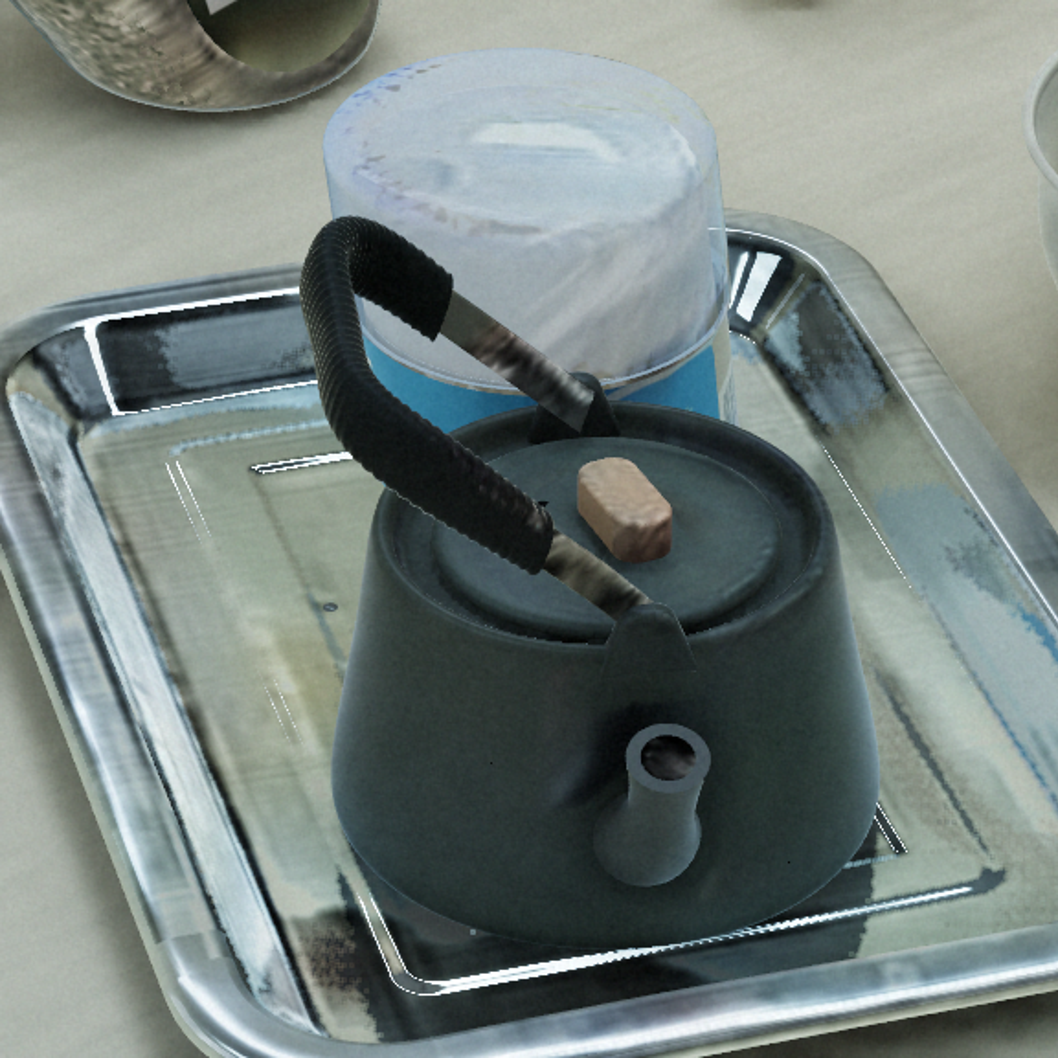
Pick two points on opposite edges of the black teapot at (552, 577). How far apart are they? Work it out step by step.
Actual size ≈ 8.3 cm
Opposite edges: (360, 590), (841, 559)
Size in pixels = √((841 - 360)² + (590 - 559)²) = 482 px
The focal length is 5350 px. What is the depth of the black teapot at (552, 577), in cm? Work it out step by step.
Depth = focal length × actual size / size in pixels = 5350 × 8.3 / 482 = 92.1 cm
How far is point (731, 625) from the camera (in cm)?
90.4
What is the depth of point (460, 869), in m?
0.920
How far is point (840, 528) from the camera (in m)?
1.038
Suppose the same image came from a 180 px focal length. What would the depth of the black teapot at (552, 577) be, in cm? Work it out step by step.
Depth = focal length × actual size / size in pixels = 180 × 8.3 / 482 = 3.1 cm
